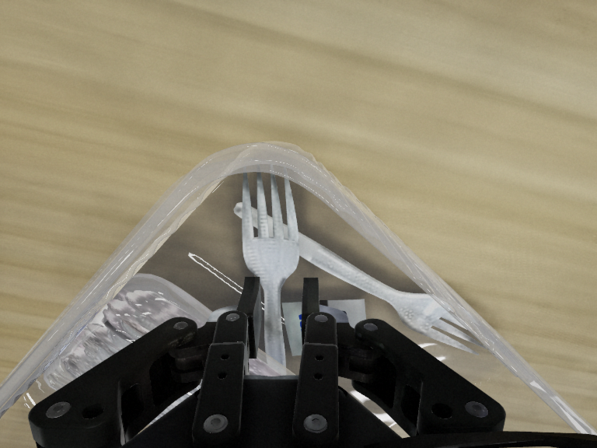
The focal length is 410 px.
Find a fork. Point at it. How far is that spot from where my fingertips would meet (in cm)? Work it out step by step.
Where the fingertips would meet: pixel (281, 294), depth ≈ 20.6 cm
Fork: pixel (258, 250), depth ≈ 19.5 cm
Forward = object depth - fingertip depth = 19.5 - 20.6 = -1.1 cm
Right of the fingertips ≈ -1.1 cm
Down from the fingertips ≈ -2.3 cm
Distance = sqrt(forward^2 + right^2 + down^2) = sqrt((-1.1)^2 + (-1.1)^2 + (-2.3)^2) = 2.8 cm
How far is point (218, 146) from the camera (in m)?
0.176
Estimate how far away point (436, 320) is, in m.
0.221
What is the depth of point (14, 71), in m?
0.160
